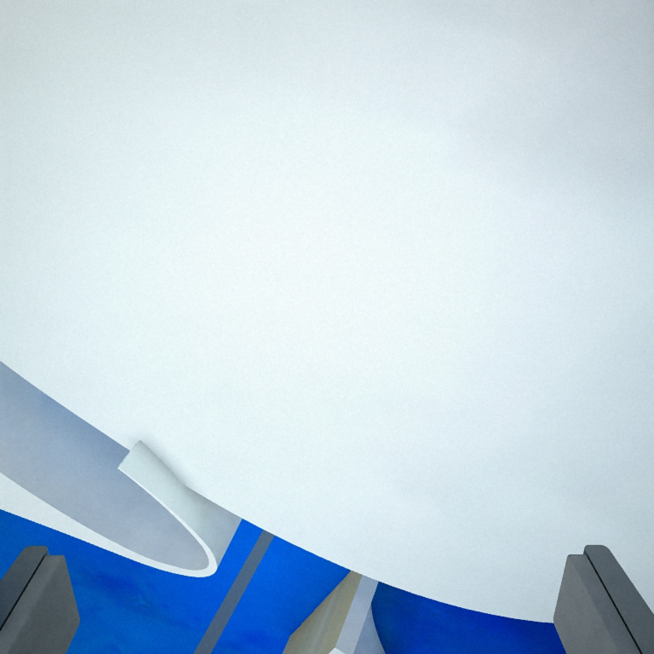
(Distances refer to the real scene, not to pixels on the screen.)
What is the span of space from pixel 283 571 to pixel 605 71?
2.117 feet

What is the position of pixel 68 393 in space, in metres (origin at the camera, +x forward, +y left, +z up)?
(0.421, 0.195, -0.050)

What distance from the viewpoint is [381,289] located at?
26.3cm

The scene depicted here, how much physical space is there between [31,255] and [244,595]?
586 mm

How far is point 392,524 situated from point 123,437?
21.4 cm

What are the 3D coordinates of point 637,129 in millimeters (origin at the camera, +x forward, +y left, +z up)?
(189, -105, 67)

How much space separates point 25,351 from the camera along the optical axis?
0.41 meters

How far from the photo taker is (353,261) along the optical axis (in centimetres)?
25.9

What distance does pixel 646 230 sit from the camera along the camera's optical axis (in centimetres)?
20.5

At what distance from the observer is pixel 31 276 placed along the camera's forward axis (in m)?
0.36

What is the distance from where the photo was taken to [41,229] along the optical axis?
329 mm

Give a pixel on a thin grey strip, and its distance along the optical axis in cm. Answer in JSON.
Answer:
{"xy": [223, 610], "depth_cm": 38.5}

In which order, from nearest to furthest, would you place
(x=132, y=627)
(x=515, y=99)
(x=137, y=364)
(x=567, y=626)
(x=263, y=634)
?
(x=567, y=626) → (x=515, y=99) → (x=137, y=364) → (x=263, y=634) → (x=132, y=627)

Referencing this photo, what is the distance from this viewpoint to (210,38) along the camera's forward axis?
22.5 centimetres

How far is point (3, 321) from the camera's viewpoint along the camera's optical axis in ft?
1.30

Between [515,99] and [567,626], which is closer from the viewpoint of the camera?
[567,626]

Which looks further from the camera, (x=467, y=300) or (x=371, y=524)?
(x=371, y=524)

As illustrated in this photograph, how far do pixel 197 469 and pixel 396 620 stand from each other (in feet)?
1.22
